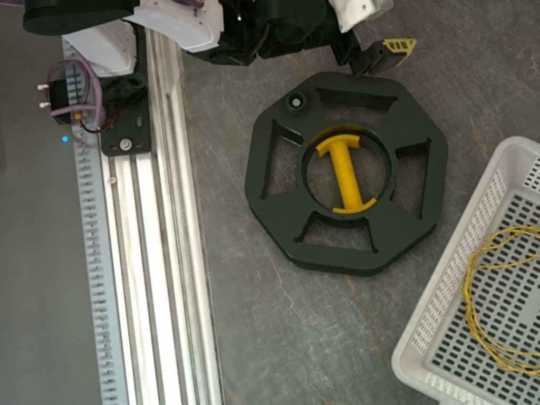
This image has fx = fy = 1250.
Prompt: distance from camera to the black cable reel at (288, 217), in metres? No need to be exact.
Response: Approx. 1.6 metres

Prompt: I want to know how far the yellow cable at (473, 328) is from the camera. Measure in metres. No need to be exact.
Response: Approx. 1.6 metres

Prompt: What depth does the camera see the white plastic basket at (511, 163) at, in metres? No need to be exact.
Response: Approx. 1.6 metres

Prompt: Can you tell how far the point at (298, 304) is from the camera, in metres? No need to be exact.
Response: Approx. 1.7 metres

